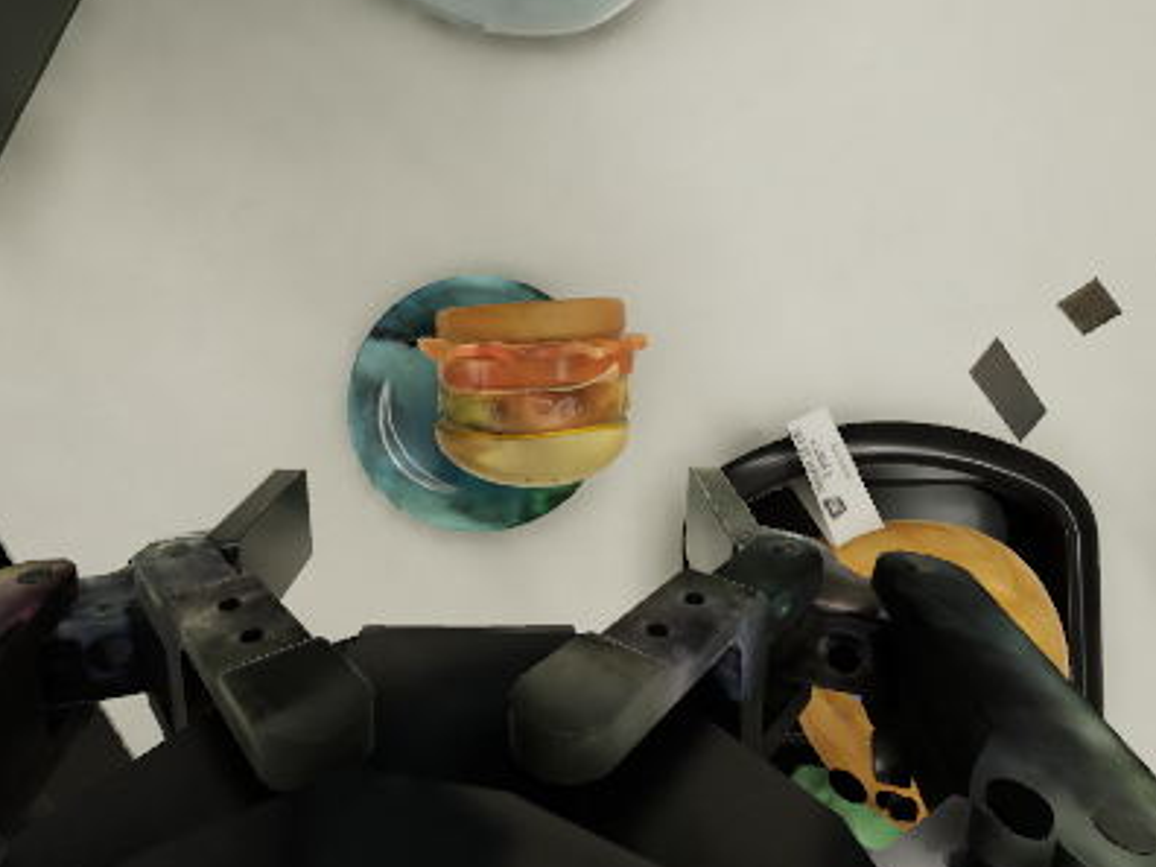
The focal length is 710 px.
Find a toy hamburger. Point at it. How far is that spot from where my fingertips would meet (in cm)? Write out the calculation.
Where the fingertips would meet: at (503, 490), depth ≈ 17.3 cm
Toy hamburger: at (529, 369), depth ≈ 21.5 cm
Ahead = object depth - fingertip depth = 21.5 - 17.3 = 4.2 cm
Right of the fingertips ≈ 0.5 cm
Down from the fingertips ≈ -2.8 cm
Total distance = sqrt(ahead^2 + right^2 + down^2) = sqrt(4.2^2 + 0.5^2 + (-2.8)^2) = 5.1 cm
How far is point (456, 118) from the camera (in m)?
0.295
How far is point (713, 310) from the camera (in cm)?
29.2
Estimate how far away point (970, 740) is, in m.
0.082
